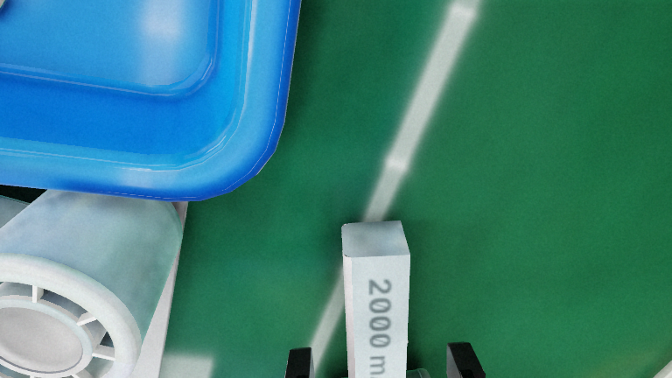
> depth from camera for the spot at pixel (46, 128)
12.4 cm.
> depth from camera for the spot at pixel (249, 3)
10.3 cm.
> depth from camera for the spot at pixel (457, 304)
24.0 cm.
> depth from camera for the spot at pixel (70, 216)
13.9 cm.
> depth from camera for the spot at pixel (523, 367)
27.8 cm.
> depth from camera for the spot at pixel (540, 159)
19.4 cm.
